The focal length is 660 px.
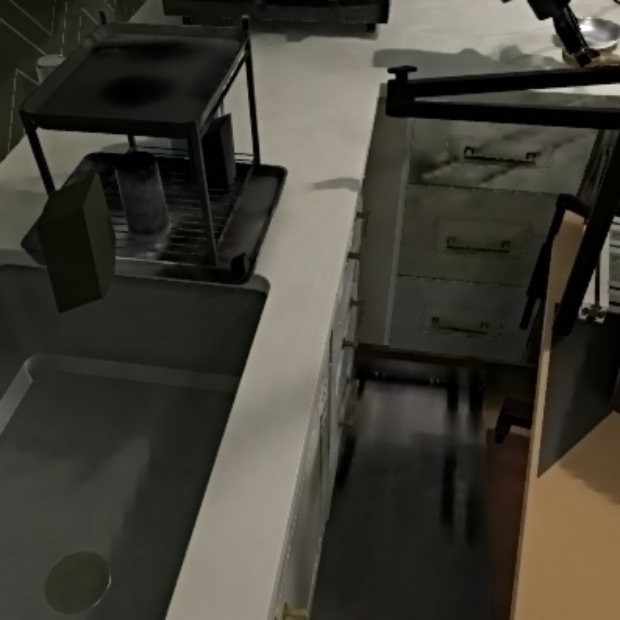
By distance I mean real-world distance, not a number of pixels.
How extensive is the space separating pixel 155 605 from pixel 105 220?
0.505 metres

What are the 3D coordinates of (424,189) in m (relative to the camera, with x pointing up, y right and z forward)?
(0.275, 0.263, 1.568)

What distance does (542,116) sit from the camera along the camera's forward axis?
0.955 metres

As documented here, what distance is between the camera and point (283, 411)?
0.778 meters

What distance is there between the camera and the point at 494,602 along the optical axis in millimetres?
1514

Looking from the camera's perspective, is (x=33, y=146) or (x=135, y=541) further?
(x=135, y=541)

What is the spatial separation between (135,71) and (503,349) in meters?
1.305

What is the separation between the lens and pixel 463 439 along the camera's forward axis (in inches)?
72.58

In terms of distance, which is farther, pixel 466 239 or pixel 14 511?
pixel 466 239

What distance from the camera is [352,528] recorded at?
1.645 m

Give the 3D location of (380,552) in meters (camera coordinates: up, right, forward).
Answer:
(-0.595, 0.172, 1.599)

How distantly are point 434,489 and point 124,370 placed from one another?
0.946 m

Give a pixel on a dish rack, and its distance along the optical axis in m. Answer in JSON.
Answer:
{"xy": [217, 230], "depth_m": 1.010}

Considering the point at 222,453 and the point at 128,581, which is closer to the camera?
the point at 222,453

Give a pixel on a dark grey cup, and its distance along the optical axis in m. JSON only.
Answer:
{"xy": [142, 211], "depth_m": 0.916}

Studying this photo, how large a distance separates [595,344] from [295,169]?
58.3 cm

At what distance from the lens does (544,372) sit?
106.6cm

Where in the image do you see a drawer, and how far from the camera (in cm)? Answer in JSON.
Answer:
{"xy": [436, 324], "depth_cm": 182.2}

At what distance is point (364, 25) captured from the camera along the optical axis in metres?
1.619

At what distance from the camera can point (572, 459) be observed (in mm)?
941
